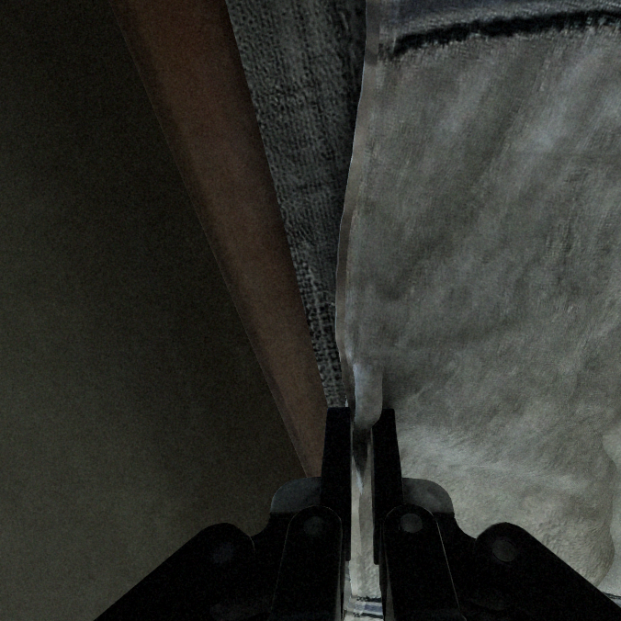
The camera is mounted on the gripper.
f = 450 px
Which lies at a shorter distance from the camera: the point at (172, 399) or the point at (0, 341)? point at (0, 341)
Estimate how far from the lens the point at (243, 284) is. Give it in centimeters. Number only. 16.1
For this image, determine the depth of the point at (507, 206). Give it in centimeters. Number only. 11.7
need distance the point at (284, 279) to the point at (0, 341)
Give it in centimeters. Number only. 10.2
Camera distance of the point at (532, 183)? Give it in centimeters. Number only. 11.4
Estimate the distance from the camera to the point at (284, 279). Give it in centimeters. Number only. 15.6
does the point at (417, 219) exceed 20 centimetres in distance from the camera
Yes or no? no
